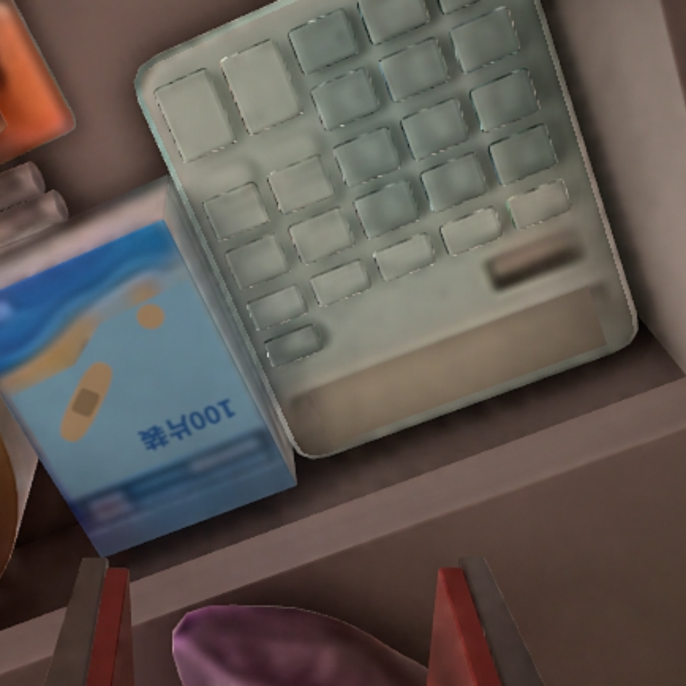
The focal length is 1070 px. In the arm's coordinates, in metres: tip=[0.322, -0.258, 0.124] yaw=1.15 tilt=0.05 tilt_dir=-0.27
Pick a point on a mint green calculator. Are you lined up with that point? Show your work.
Mint green calculator: pixel (456, 225)
Where the gripper would land: (248, 195)
Gap right in the picture ~ 0.063 m
Gap up in the picture ~ -0.008 m
Picture right, in the arm's axes = (cos(yaw), sin(yaw)) = (cos(1.15), sin(1.15)) = (0.408, 0.913)
Picture up, in the arm's axes = (-sin(yaw), cos(yaw)) = (-0.913, 0.408)
Move = gap right * picture right + gap up * picture up = 0.063 * (0.408, 0.913) + (-0.008) * (-0.913, 0.408) = (0.033, 0.054) m
Goal = tip + move = (0.322, -0.258) + (0.033, 0.054) = (0.355, -0.204) m
Length of the move = sqrt(0.033**2 + 0.054**2) = 0.063 m
Lined up (within 0.02 m)? 0.063 >= 0.02, so no
